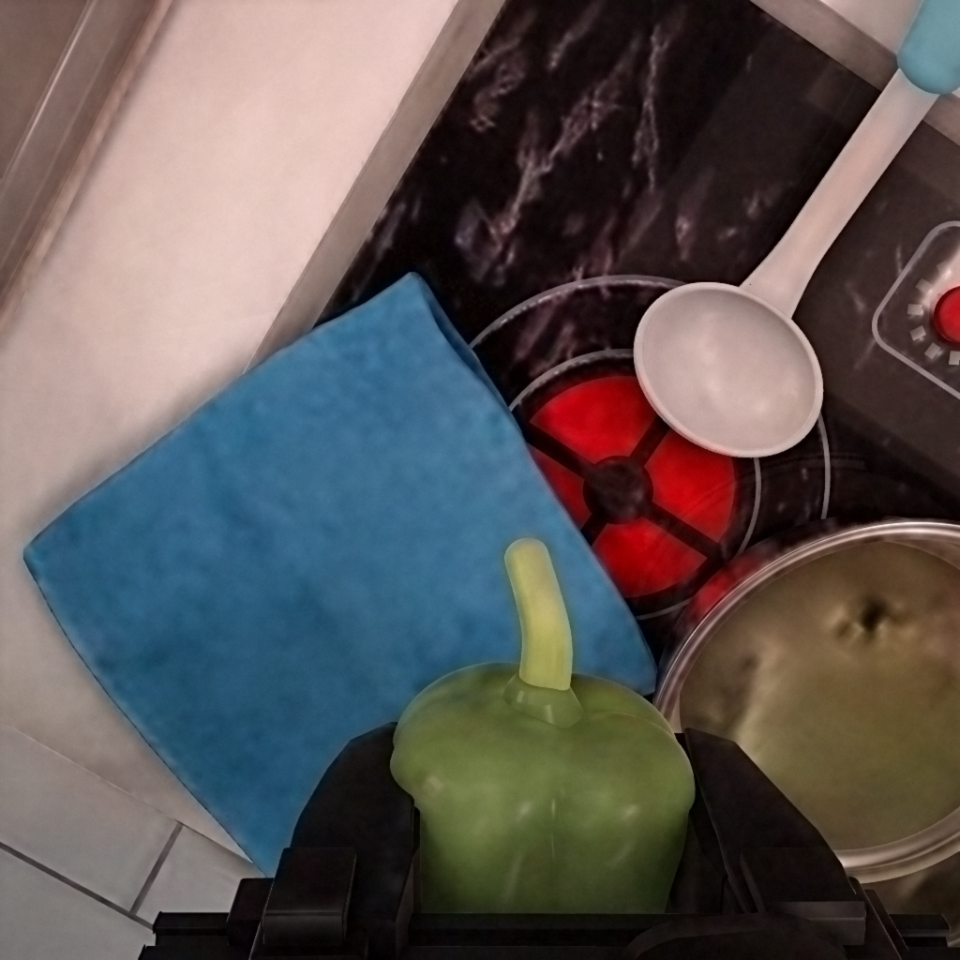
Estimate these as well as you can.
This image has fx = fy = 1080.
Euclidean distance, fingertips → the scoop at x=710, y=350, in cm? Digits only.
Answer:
10
